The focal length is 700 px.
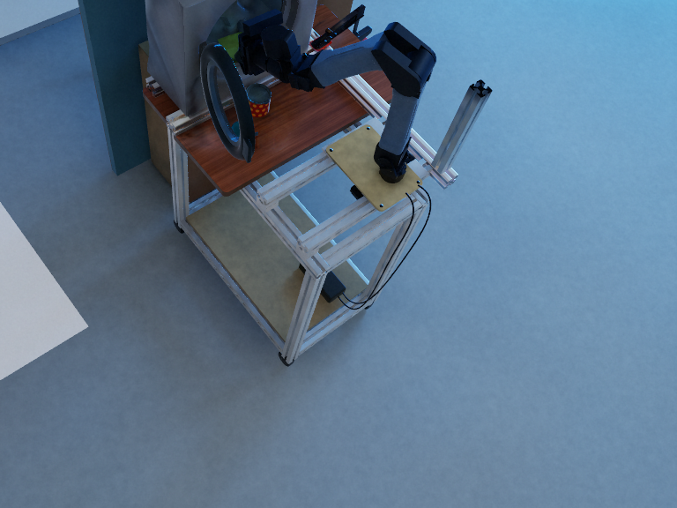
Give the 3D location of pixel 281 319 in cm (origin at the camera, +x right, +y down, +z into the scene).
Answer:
(-17.8, 20.5, 218.3)

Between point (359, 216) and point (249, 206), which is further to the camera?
point (249, 206)

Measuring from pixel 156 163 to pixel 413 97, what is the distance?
4.360ft

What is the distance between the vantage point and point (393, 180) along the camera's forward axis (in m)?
1.675

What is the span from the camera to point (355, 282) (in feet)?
7.502

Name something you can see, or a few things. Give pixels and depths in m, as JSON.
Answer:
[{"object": "round washing machine door", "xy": [232, 121], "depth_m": 1.528}]

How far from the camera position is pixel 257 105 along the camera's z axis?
1.733 metres

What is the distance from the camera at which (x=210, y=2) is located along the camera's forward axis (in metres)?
1.426

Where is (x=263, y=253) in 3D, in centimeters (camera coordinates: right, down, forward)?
(-24.6, -0.1, 227.9)

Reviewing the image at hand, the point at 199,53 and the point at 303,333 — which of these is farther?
the point at 303,333

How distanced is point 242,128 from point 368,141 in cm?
41.5

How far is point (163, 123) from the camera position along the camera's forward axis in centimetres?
219.9

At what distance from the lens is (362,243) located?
167.9 cm

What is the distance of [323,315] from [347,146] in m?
0.678

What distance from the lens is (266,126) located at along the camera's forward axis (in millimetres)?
1768

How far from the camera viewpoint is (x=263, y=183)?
2.404 meters

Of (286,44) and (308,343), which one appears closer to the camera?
(286,44)

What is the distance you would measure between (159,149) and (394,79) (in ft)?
3.969
